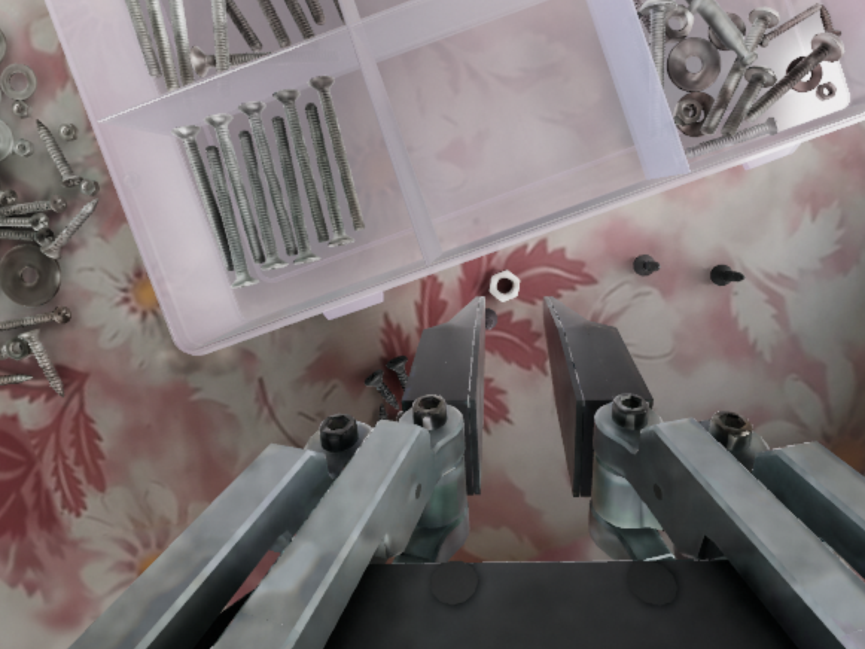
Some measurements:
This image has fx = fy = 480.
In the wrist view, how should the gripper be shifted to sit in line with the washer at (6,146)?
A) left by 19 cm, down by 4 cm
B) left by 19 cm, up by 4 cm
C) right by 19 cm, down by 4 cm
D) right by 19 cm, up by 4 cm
B)
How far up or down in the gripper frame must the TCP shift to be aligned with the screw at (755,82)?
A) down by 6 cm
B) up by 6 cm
B)
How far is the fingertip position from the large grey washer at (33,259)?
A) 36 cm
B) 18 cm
B)
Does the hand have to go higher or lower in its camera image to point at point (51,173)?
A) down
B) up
B)
